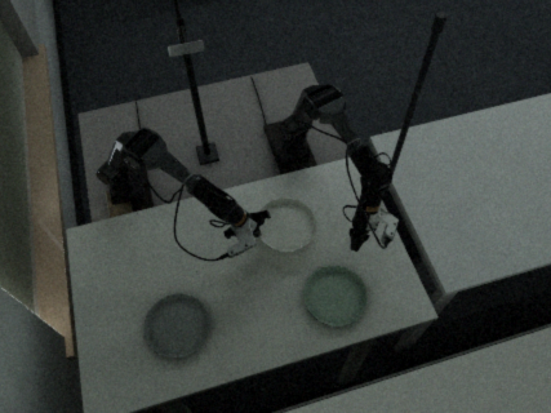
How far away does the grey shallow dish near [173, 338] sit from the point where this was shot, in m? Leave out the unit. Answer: 1.41
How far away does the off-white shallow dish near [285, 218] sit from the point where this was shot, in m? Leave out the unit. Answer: 1.56
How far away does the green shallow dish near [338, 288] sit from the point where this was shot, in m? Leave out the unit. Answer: 1.48
